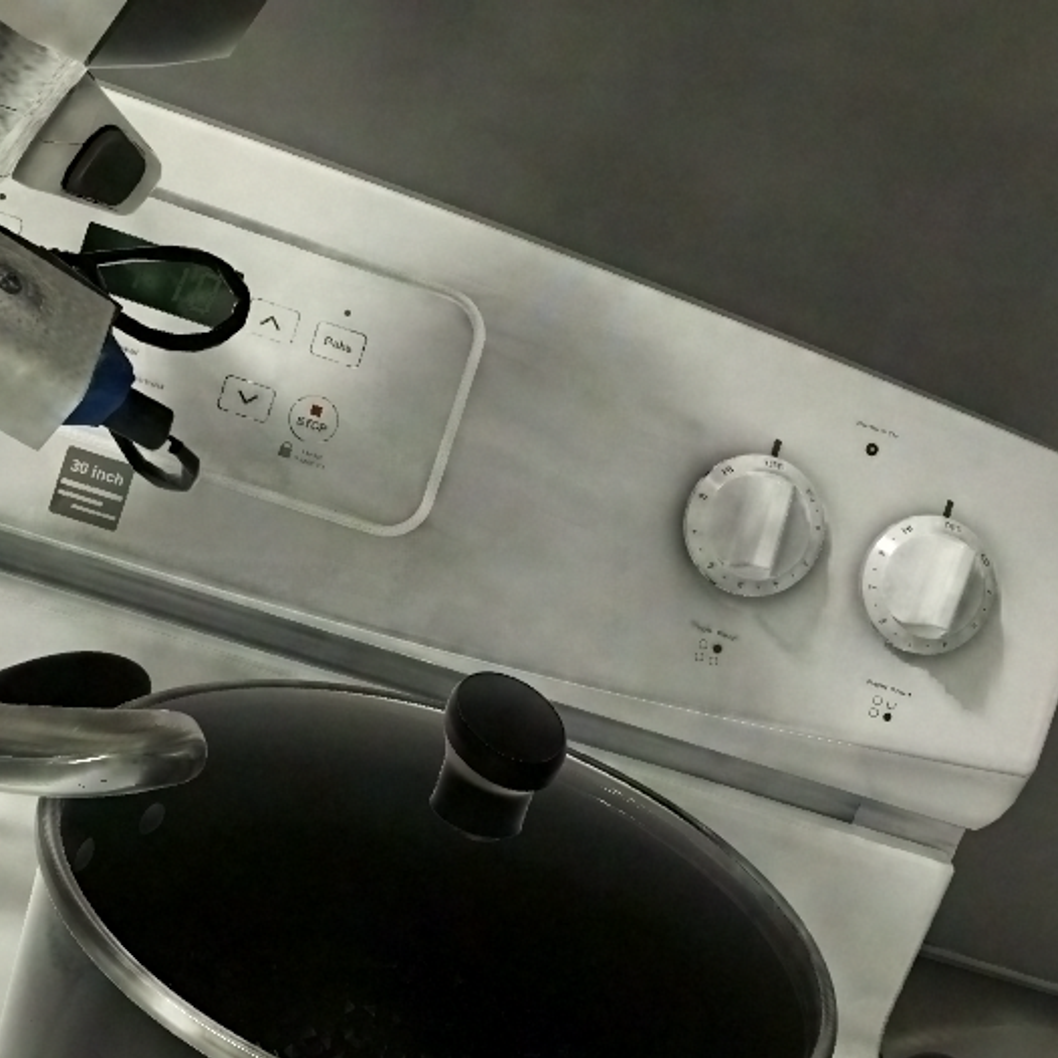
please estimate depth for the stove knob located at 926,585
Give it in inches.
22.0 in
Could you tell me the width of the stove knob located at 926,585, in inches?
2.1 in
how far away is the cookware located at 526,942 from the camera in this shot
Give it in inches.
14.5 in
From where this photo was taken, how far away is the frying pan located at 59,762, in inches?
10.1 in
